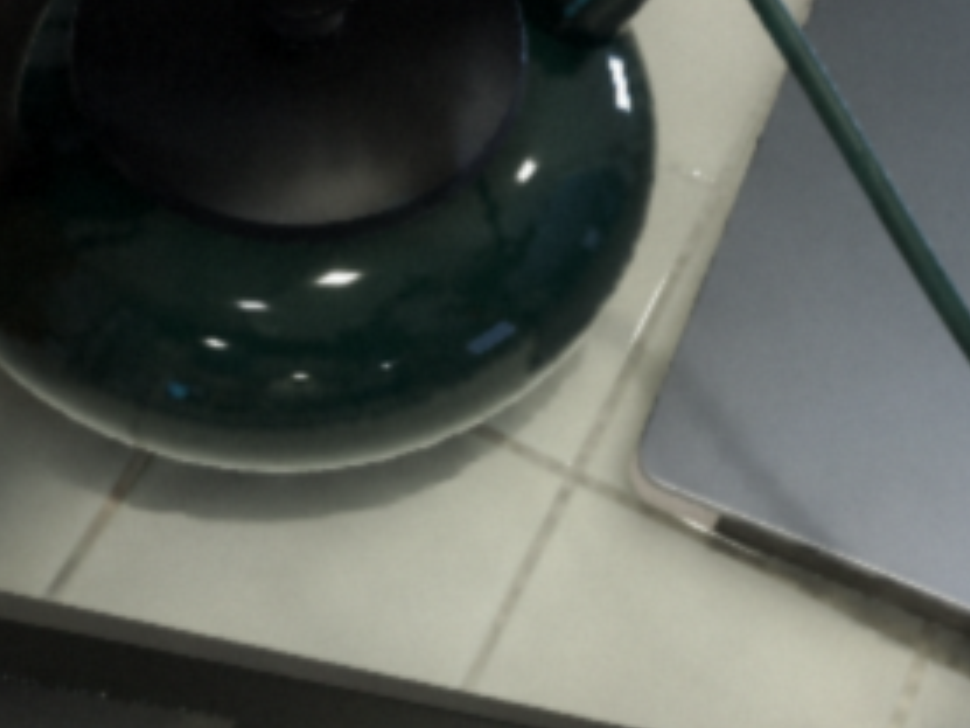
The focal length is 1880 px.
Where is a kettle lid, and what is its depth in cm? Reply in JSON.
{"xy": [341, 96], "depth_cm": 47.6}
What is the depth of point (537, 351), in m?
0.49
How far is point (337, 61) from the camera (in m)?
0.48
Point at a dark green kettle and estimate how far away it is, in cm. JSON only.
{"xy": [548, 218], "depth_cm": 49.2}
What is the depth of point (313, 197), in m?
0.47
